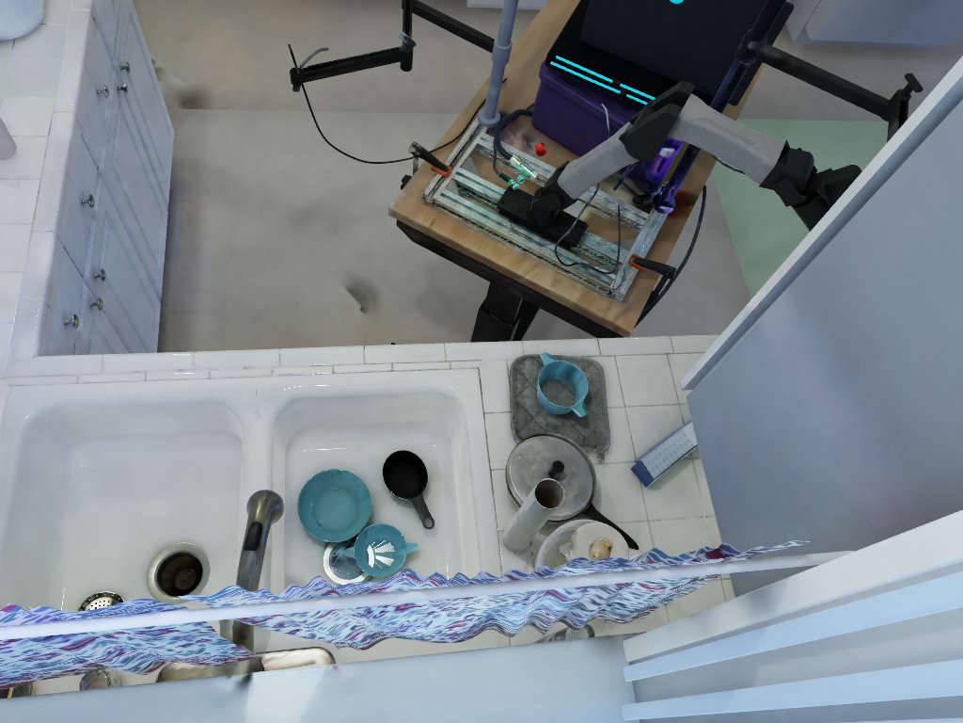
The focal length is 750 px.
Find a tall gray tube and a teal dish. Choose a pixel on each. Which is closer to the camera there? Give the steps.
Tall gray tube: at (539, 512), depth: about 107.5 cm
Teal dish: at (326, 504), depth: about 149.1 cm
Compare the depths: 107.5 < 149.1
Answer: tall gray tube
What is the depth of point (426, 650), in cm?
120.6
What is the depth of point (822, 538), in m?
0.668
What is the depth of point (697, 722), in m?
0.708
